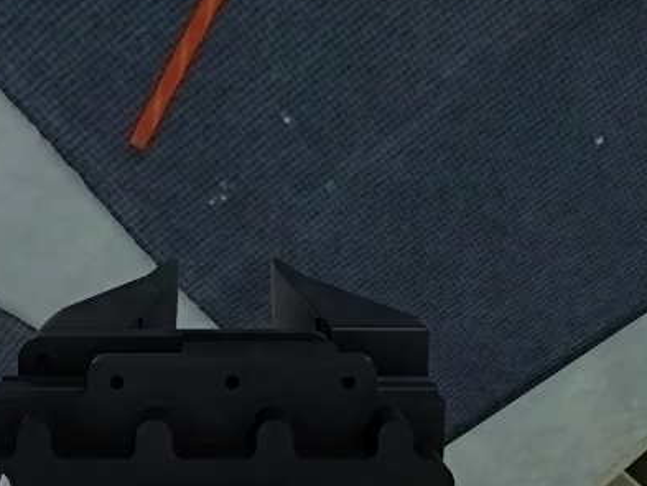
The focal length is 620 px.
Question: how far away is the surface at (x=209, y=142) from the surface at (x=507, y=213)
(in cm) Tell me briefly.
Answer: Looks like 18.8 centimeters.

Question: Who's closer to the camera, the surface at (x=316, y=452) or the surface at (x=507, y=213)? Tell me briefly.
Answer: The surface at (x=316, y=452).

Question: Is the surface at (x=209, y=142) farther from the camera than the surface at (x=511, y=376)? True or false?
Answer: False

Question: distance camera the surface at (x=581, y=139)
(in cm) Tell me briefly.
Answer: About 38.9 centimeters.

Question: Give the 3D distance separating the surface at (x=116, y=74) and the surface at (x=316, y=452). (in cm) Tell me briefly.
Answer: 24.2 centimeters or so.

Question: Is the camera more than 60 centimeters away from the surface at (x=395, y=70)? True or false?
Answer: False

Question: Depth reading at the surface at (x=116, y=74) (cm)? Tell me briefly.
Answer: About 29.2 centimeters from the camera.

